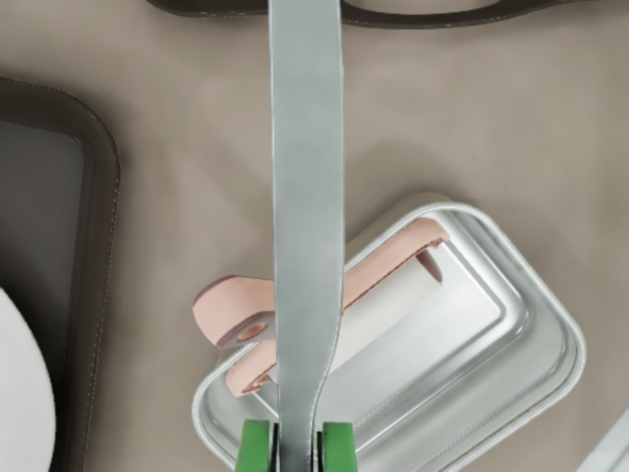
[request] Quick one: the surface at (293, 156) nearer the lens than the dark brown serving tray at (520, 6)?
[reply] yes
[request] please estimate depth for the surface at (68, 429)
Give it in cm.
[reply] 37.1 centimetres
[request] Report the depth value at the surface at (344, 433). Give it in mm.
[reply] 145 millimetres
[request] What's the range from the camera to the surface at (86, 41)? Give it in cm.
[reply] 31.4 centimetres
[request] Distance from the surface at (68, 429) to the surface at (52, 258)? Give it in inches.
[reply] 4.3 inches
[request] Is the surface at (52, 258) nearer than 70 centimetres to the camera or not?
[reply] yes
